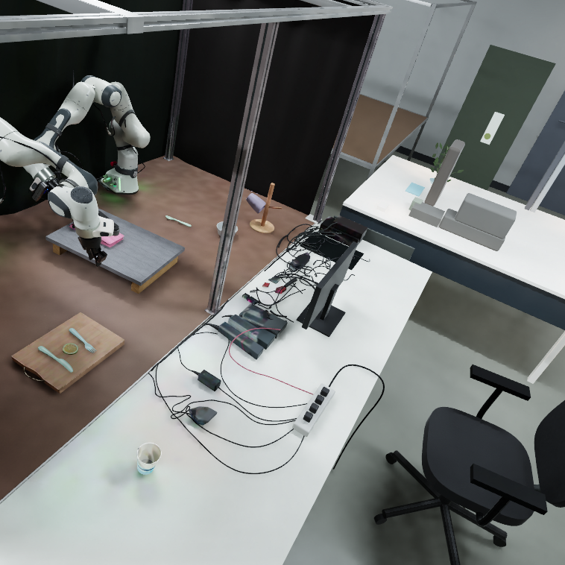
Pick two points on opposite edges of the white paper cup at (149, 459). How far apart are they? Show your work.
Real size ≈ 9.2 cm
Edges: (149, 442), (149, 473)
Size in the image = 473 - 442 = 31 px
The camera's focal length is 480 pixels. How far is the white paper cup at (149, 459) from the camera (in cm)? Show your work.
Depth = focal length * real size / size in the image = 480 * 9.2 / 31 = 142.5 cm
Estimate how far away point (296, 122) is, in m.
2.837
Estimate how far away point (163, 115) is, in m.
3.128
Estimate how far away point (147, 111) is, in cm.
299.5
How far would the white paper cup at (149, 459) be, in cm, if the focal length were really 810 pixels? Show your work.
Depth = focal length * real size / size in the image = 810 * 9.2 / 31 = 240.4 cm
